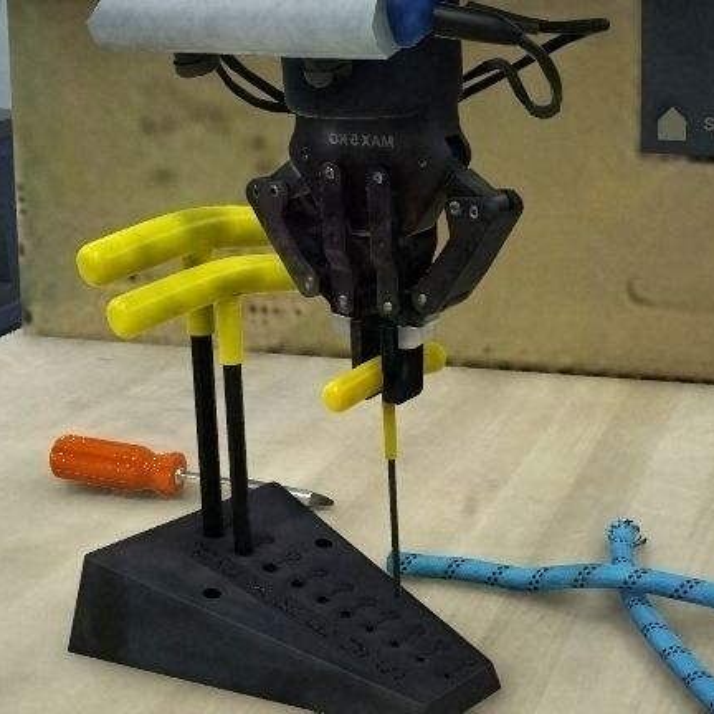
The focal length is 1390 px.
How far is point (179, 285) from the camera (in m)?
0.646
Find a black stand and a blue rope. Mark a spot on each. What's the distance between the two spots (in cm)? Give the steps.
Black stand: at (190, 604), depth ≈ 66.5 cm
Blue rope: at (699, 683), depth ≈ 63.8 cm
Difference in the image plane ≈ 24.1 cm
Depth difference = 66.5 - 63.8 = 2.7 cm
Straight-line distance = sqrt(difference in the image plane^2 + depth difference^2) = sqrt(24.1^2 + 2.7^2) = 24.3 cm
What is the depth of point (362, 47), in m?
0.465
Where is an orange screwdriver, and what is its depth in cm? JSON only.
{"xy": [99, 461], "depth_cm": 89.0}
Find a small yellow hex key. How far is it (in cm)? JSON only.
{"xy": [352, 384], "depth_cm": 59.4}
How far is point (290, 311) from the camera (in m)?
1.199
